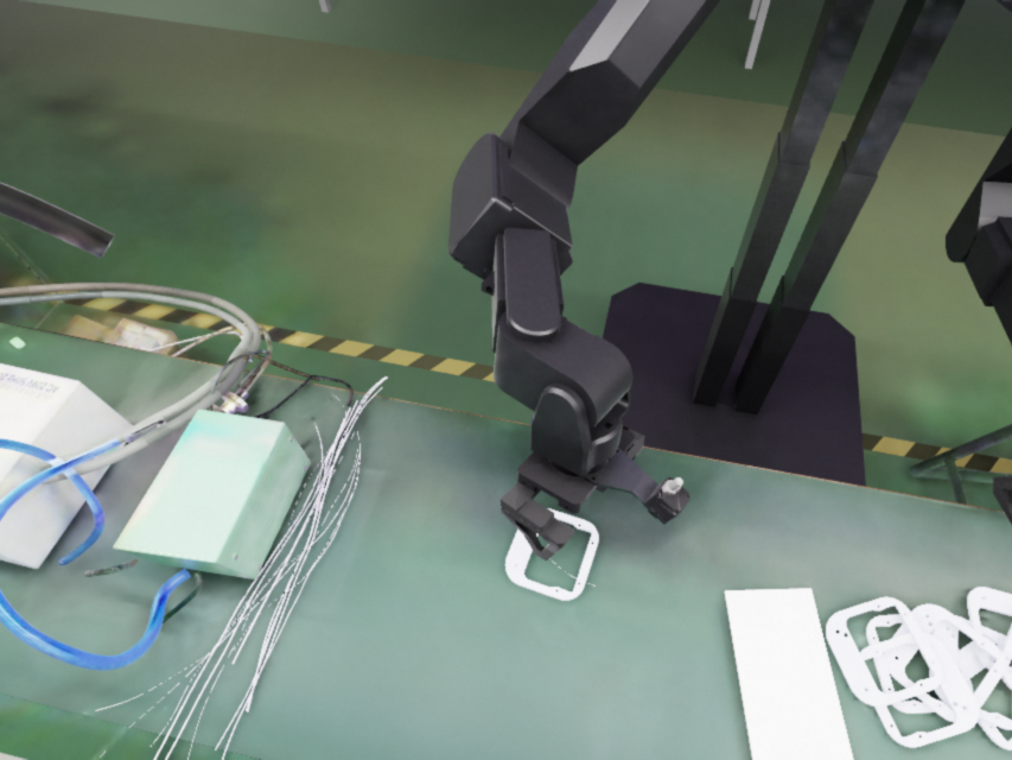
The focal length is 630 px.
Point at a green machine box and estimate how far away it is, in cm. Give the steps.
Pixel: (247, 500)
Edges: (155, 477), (270, 547)
Size in pixels = √((270 − 155)² + (547 − 477)²) = 135 px
True size ≈ 12.6 cm
Distance from the camera = focal length × true size ÷ size in pixels = 630 × 12.6 ÷ 135 = 58.8 cm
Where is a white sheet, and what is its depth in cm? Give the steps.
Pixel: (801, 682)
Edges: (739, 683), (830, 668)
Size in pixels = √((830 − 739)² + (683 − 668)²) = 92 px
True size ≈ 9.2 cm
Distance from the camera = focal length × true size ÷ size in pixels = 630 × 9.2 ÷ 92 = 63.0 cm
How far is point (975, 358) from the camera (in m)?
1.818
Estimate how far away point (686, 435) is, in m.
1.371
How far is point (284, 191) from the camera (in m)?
2.146
